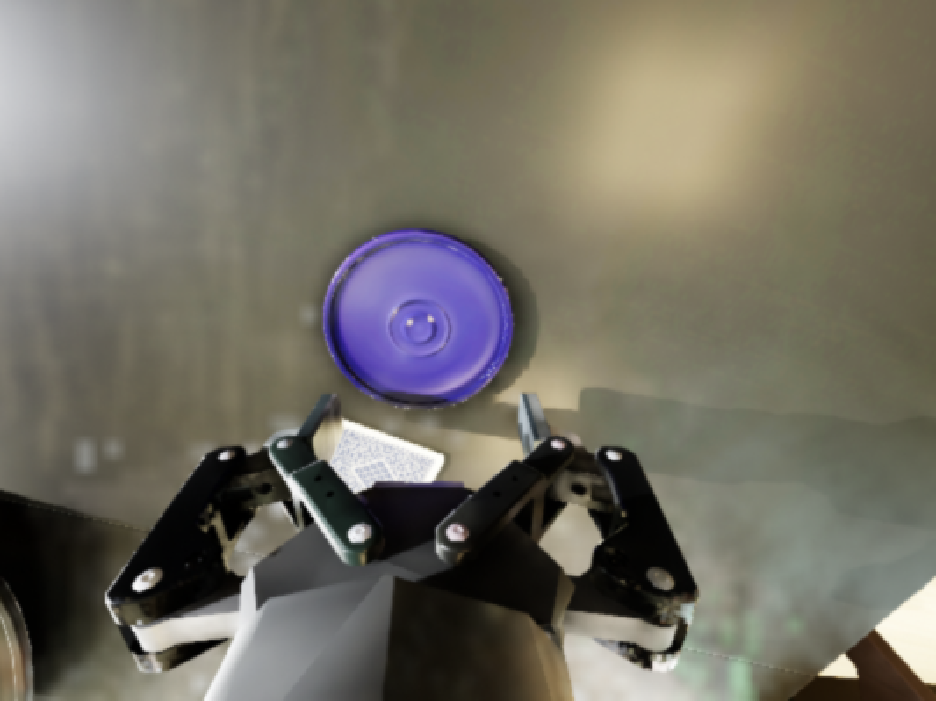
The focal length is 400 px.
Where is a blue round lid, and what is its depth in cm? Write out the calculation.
Location: (453, 306)
Opposite edges: (323, 318), (512, 318)
Apparent span = 512 - 323 = 189 px
Real span ≈ 8.7 cm
Depth = focal length * real span / apparent span = 400 * 8.7 / 189 = 18.4 cm
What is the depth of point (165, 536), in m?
0.108
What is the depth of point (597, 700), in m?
0.325
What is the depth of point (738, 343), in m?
0.197
